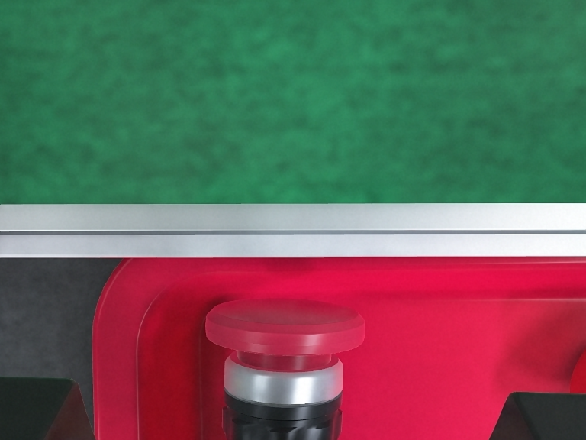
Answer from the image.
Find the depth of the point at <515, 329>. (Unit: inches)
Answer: 7.7 in
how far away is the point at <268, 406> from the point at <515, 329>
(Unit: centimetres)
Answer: 10.0 cm
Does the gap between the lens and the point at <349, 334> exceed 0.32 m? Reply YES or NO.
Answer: NO
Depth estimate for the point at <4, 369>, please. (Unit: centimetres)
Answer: 20.2 cm
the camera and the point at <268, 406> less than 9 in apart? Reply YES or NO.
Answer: YES
